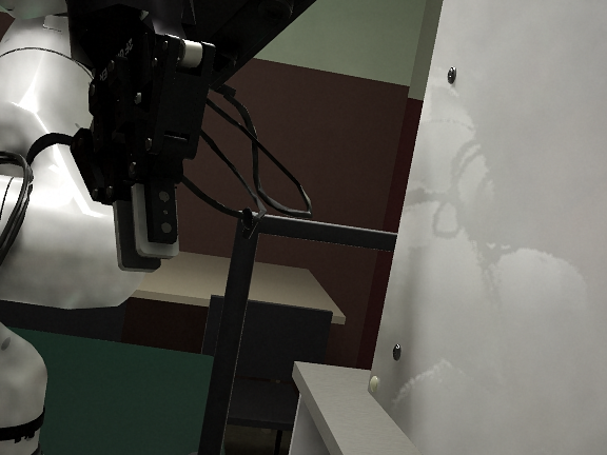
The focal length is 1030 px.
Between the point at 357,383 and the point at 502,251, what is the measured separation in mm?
1873

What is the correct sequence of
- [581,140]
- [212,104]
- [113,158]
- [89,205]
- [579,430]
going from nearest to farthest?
[579,430], [581,140], [113,158], [212,104], [89,205]

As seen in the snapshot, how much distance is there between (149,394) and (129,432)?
179 millimetres

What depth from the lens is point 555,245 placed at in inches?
16.86

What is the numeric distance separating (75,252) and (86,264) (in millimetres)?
15

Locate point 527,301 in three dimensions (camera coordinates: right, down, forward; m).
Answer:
(0.098, 0.032, 0.446)

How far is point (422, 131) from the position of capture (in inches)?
23.43

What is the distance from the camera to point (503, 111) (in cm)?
49.4

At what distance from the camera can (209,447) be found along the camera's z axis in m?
1.392

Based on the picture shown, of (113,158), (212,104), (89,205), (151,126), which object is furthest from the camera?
(89,205)

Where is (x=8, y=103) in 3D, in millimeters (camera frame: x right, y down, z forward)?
(-273, -115, 953)

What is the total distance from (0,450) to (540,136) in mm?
630

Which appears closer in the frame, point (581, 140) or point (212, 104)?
point (581, 140)

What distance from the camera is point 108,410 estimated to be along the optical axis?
158.4 cm

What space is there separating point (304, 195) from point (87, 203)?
0.312 m

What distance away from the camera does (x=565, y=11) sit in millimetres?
447

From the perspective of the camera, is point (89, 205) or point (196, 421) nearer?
point (89, 205)

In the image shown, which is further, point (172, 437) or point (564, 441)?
point (172, 437)

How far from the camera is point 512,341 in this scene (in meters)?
0.454

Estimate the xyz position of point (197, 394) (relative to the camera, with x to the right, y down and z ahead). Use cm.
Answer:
(-17.8, 28.1, 173.0)

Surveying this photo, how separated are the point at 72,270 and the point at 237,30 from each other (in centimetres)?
34.3

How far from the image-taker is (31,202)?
88.2 cm

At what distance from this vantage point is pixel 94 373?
174.4 centimetres
